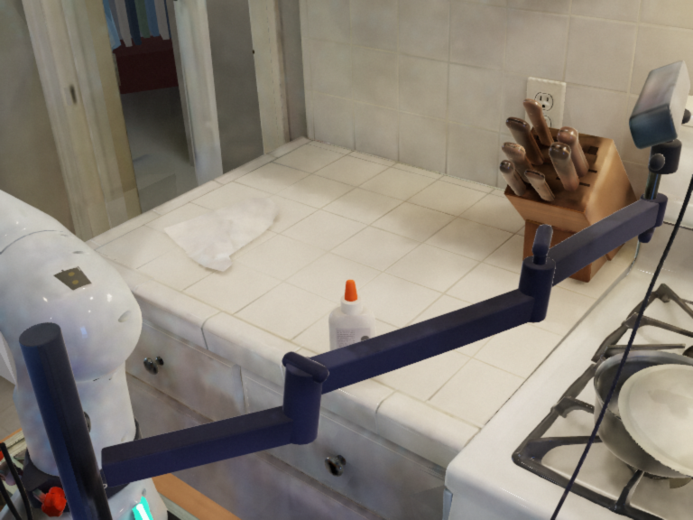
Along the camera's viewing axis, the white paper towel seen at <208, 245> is 1.37 m out.
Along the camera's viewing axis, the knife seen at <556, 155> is 1.02 m out.
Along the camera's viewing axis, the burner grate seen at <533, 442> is 0.92 m out.
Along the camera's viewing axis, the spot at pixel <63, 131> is 2.36 m out.
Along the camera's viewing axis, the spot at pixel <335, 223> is 1.43 m out.
